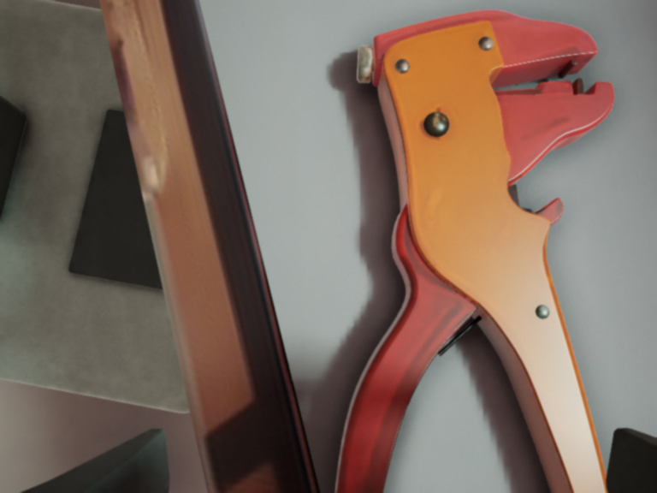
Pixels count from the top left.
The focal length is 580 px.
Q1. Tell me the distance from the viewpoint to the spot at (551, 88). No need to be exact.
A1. about 18 cm

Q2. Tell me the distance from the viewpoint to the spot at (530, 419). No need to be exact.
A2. about 17 cm

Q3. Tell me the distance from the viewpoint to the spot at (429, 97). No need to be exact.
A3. about 17 cm

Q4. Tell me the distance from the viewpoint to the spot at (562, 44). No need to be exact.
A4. about 18 cm

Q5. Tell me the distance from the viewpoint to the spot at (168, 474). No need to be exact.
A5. about 12 cm

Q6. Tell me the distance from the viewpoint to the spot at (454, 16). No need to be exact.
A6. about 18 cm

